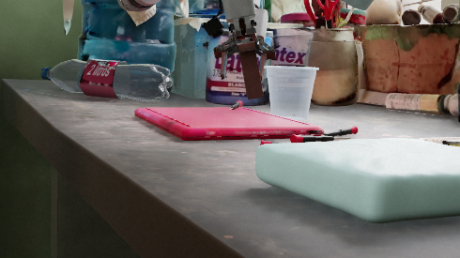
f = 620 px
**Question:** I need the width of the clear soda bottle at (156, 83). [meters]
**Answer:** 0.09 m

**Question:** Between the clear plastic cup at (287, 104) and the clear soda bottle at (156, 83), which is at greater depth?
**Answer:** the clear soda bottle

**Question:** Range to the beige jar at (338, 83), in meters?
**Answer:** 1.56 m

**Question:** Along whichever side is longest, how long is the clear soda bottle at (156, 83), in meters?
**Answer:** 0.32 m

